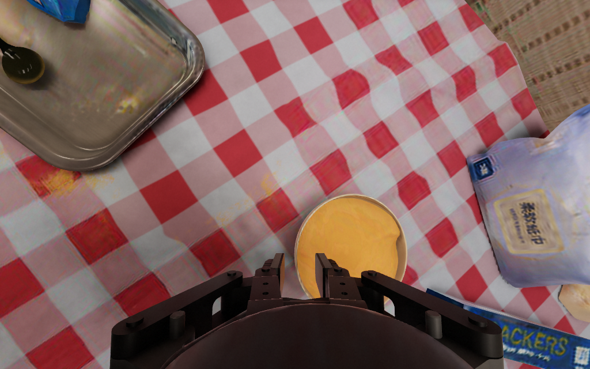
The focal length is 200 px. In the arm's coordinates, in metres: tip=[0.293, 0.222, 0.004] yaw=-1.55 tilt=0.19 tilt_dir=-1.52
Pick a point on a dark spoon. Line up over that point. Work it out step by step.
Dark spoon: at (32, 66)
Spot straight below the gripper: (284, 242)
Offset right in the image ≈ -0.256 m
Offset up in the image ≈ 0.187 m
Image right, in the arm's axes = (cos(yaw), sin(yaw)) = (cos(-1.55), sin(-1.55)) = (0.021, -1.000)
Image up, in the arm's axes = (-sin(yaw), cos(yaw)) = (1.000, 0.021)
Move = offset right × image right + offset up × image up = -0.256 × (0.021, -1.000) + 0.187 × (1.000, 0.021) = (0.182, 0.260) m
Target = tip + move = (0.293, 0.222) + (0.182, 0.260) = (0.475, 0.482) m
Length of the move = √(0.182² + 0.260²) = 0.317 m
Lined up already (within 0.02 m)? 0.317 ≥ 0.02, so no
